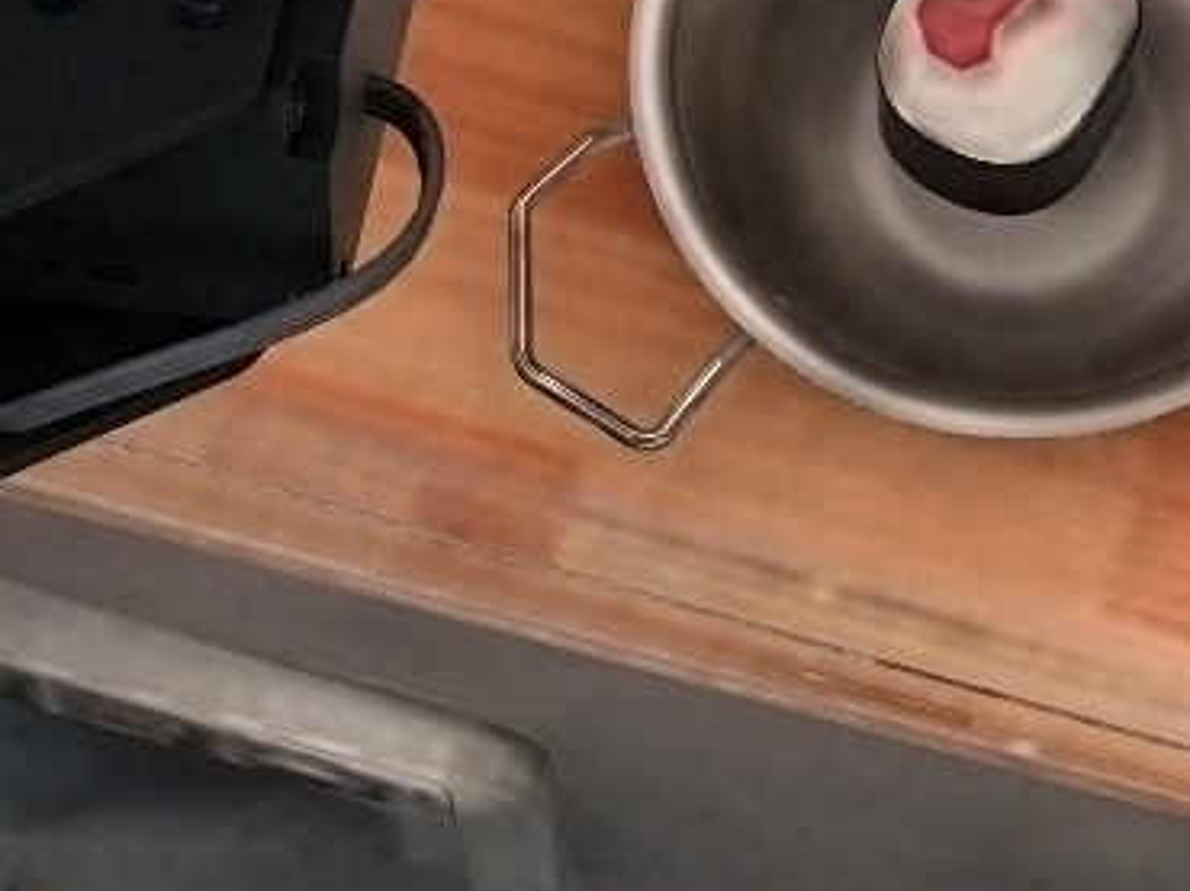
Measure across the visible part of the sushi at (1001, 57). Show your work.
Physical size: about 3.3 cm
Opposite edges: (894, 3), (1121, 117)
Apparent size = sqrt((1121 - 894)^2 + (117 - 3)^2) = 254 px
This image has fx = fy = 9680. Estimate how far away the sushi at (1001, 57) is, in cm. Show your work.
Distance from the camera = focal length * physical size / apparent size = 9680 * 3.3 / 254 = 125.8 cm
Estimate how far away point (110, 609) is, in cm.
124.0
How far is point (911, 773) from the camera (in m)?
1.212
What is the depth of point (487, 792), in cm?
124.1
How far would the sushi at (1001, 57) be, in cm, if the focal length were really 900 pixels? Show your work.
Distance from the camera = focal length * physical size / apparent size = 900 * 3.3 / 254 = 11.7 cm
